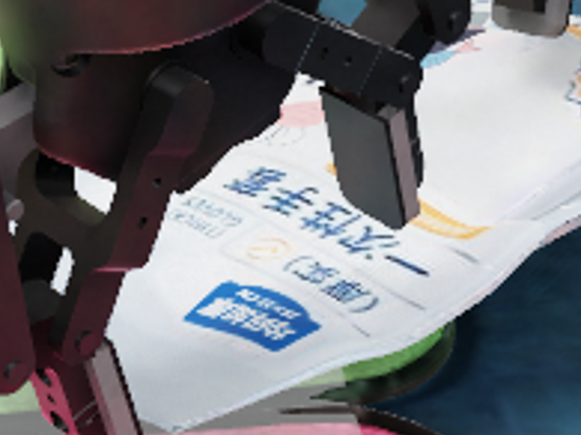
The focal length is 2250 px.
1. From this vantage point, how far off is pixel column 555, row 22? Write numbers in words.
Six hundred sixteen millimetres.
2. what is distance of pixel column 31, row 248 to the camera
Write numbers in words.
Four hundred eighty-four millimetres.
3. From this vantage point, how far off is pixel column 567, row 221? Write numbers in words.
Six hundred three millimetres.
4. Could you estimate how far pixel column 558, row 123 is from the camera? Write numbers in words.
Six hundred twenty millimetres.
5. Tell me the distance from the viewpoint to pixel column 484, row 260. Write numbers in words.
Five hundred seventy millimetres.
